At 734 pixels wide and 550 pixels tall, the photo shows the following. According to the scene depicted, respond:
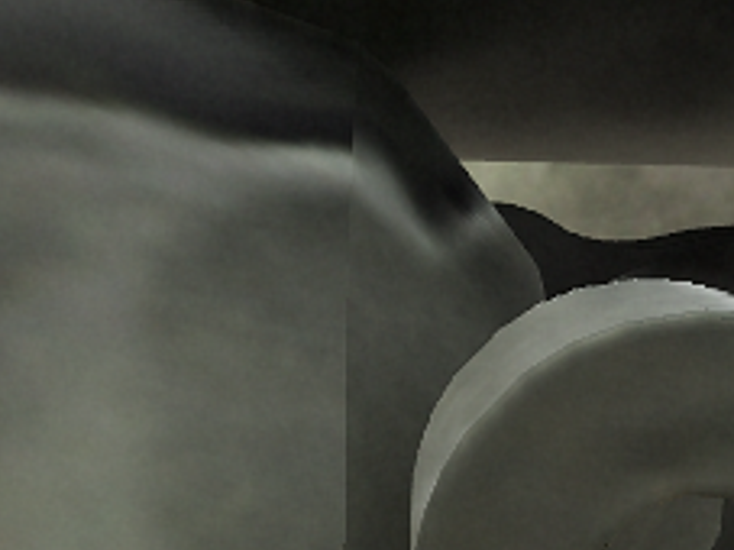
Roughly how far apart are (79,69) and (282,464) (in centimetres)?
2.6

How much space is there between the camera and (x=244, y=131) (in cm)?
8.2

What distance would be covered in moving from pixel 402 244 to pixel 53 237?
0.076ft

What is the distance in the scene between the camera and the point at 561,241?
0.482ft

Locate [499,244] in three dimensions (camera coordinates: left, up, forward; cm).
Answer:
(-1.0, 0.2, 10.1)

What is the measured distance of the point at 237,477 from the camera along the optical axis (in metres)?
0.068

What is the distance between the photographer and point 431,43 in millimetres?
101

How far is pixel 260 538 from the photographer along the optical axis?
0.068 metres

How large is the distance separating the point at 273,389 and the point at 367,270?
1.1cm

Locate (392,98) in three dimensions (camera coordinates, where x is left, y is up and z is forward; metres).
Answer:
(-0.002, 0.013, 0.099)

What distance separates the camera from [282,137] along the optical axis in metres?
0.083

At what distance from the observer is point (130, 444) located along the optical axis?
0.067m

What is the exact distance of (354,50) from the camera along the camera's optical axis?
0.099 meters

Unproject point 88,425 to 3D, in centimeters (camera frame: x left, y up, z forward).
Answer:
(1.4, -0.7, 6.6)

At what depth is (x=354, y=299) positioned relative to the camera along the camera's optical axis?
7.7 centimetres
